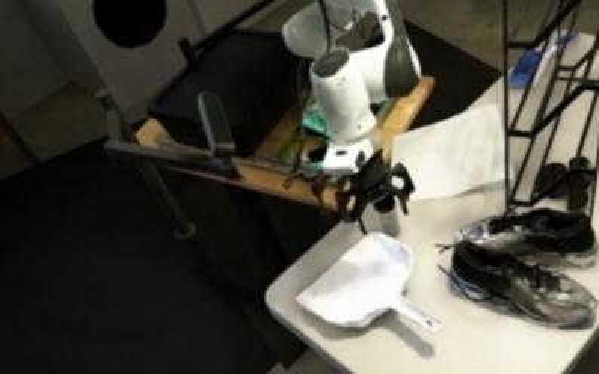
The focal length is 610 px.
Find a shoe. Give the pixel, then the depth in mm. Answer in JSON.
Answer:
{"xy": [565, 302], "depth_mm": 1087}

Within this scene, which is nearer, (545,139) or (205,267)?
(545,139)

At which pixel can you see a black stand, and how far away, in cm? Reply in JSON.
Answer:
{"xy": [598, 86], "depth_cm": 101.8}

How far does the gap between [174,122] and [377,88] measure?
0.963m

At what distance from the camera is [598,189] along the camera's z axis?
1325mm

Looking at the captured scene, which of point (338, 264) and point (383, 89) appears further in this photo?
point (338, 264)

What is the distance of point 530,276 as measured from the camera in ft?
3.698

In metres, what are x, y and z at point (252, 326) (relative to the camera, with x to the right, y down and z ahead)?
(-0.184, 0.550, 2.376)

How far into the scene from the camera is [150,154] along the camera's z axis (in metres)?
1.255

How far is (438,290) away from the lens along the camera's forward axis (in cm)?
124.5

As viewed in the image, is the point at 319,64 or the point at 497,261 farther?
the point at 497,261

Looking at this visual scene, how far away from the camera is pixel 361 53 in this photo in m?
1.094

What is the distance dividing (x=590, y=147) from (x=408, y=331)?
656 millimetres

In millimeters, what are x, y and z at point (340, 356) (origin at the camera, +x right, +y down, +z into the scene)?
(82, 340, 1194)

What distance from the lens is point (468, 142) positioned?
4.957 ft

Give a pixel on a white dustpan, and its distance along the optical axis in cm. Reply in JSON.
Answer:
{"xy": [380, 270], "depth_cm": 131.8}

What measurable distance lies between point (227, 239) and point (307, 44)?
1.350m

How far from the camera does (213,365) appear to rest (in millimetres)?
2294

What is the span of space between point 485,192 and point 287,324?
555 millimetres

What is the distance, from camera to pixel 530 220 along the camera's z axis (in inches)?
46.99
